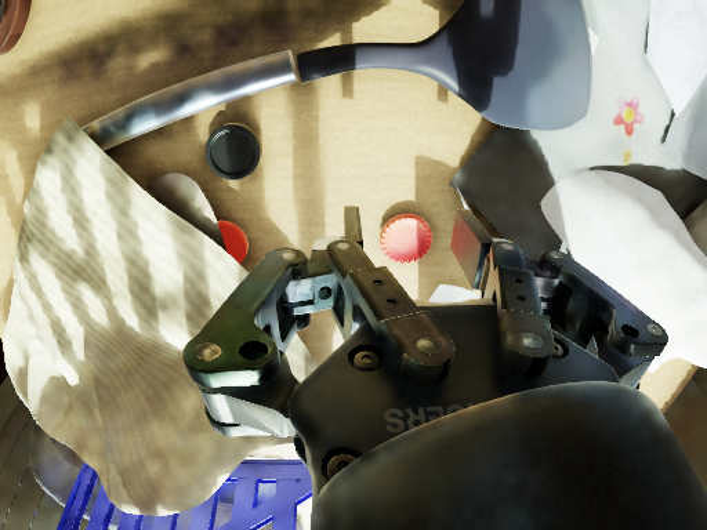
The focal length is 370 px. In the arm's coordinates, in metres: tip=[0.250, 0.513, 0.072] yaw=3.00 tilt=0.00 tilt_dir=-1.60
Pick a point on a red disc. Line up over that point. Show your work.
Red disc: at (413, 242)
Spot straight below the gripper: (392, 192)
Error right in the picture ~ 0.013 m
Error up in the picture ~ -0.030 m
Picture right, in the arm's axes = (cos(yaw), sin(yaw)) = (cos(3.00), sin(3.00)) = (-0.990, 0.141)
Picture up, in the arm's axes = (-sin(yaw), cos(yaw)) = (-0.141, -0.990)
Move = error right * picture right + error up * picture up = 0.013 * (-0.990, 0.141) + (-0.030) * (-0.141, -0.990) = (-0.009, 0.032) m
New position = tip + move = (0.250, 0.513) + (-0.009, 0.032) = (0.241, 0.545) m
Distance to move = sqrt((-0.009)**2 + 0.032**2) = 0.033 m
Lined up to begin with (within 0.02 m)? 0.033 >= 0.02, so no
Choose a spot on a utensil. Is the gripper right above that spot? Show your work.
Utensil: at (550, 76)
Spot straight below the gripper: (392, 192)
Error right in the picture ~ 0.079 m
Error up in the picture ~ 0.077 m
Picture right, in the arm's axes = (cos(yaw), sin(yaw)) = (cos(3.00), sin(3.00)) = (-0.990, 0.141)
Picture up, in the arm's axes = (-sin(yaw), cos(yaw)) = (-0.141, -0.990)
Move = error right * picture right + error up * picture up = 0.079 * (-0.990, 0.141) + 0.077 * (-0.141, -0.990) = (-0.089, -0.065) m
New position = tip + move = (0.250, 0.513) + (-0.089, -0.065) = (0.161, 0.448) m
Distance to move = sqrt((-0.089)**2 + (-0.065)**2) = 0.110 m
Lined up (within 0.02 m)? 0.110 >= 0.02, so no
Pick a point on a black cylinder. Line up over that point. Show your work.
Black cylinder: at (223, 148)
Spot straight below the gripper: (392, 192)
Error right in the picture ~ -0.096 m
Error up in the picture ~ 0.029 m
Picture right, in the arm's axes = (cos(yaw), sin(yaw)) = (cos(3.00), sin(3.00)) = (-0.990, 0.141)
Picture up, in the arm's axes = (-sin(yaw), cos(yaw)) = (-0.141, -0.990)
Move = error right * picture right + error up * picture up = -0.096 * (-0.990, 0.141) + 0.029 * (-0.141, -0.990) = (0.091, -0.042) m
New position = tip + move = (0.250, 0.513) + (0.091, -0.042) = (0.341, 0.471) m
Distance to move = sqrt(0.091**2 + (-0.042)**2) = 0.100 m
Lined up to begin with (within 0.02 m)? 0.100 >= 0.02, so no
